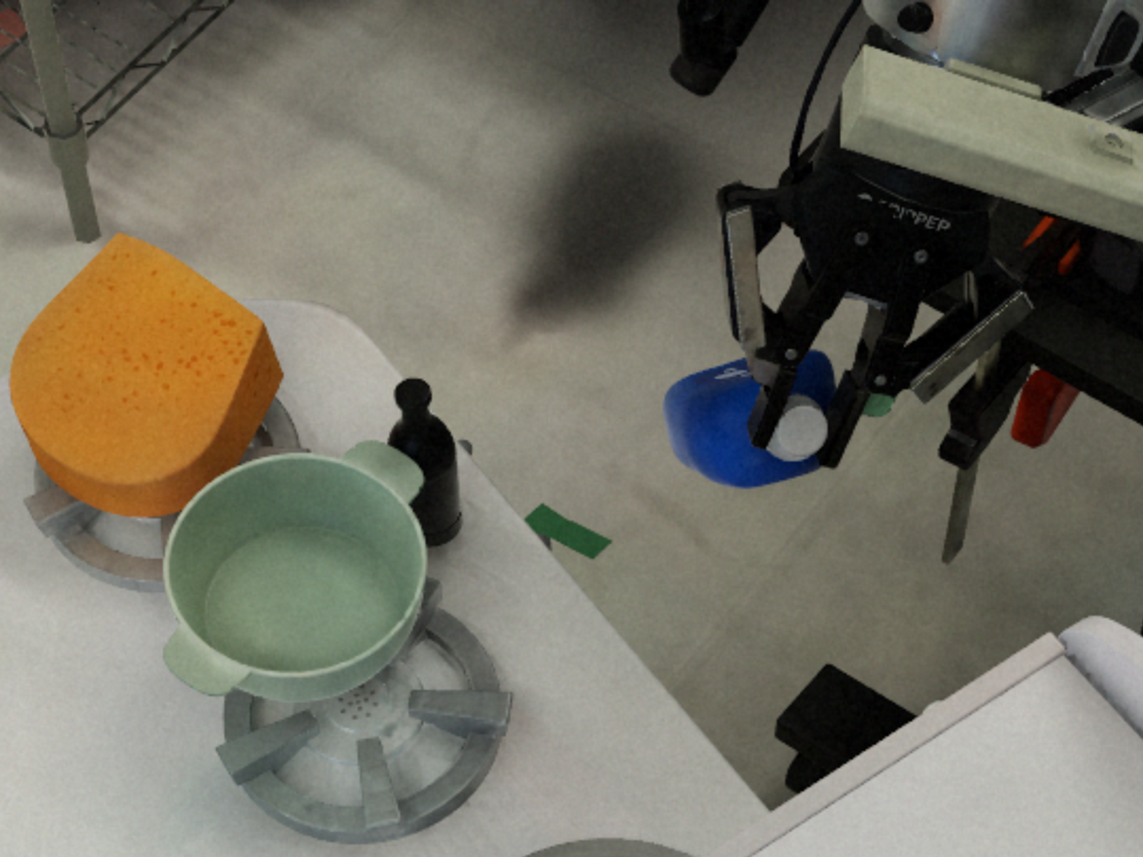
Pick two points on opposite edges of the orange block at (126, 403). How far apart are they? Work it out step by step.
Real size ≈ 12.1 cm
Edges: (65, 490), (212, 283)
Apparent size = √((212 - 65)² + (490 - 283)²) = 254 px
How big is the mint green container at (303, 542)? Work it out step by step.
Real size ≈ 12.0 cm
Edges: (163, 571), (427, 571)
Apparent size = 427 - 163 = 264 px
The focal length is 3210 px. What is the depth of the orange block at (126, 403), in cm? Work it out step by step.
Depth = focal length · real size / apparent size = 3210 · 12.1 / 254 = 152.9 cm
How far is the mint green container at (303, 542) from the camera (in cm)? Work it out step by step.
Depth = focal length · real size / apparent size = 3210 · 12.0 / 264 = 145.9 cm
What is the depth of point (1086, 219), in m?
1.191
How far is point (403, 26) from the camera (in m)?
2.905
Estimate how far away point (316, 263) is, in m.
2.777
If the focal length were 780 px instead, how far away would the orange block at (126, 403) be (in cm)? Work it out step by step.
Depth = focal length · real size / apparent size = 780 · 12.1 / 254 = 37.2 cm
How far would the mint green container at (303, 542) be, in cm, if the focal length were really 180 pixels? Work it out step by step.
Depth = focal length · real size / apparent size = 180 · 12.0 / 264 = 8.2 cm
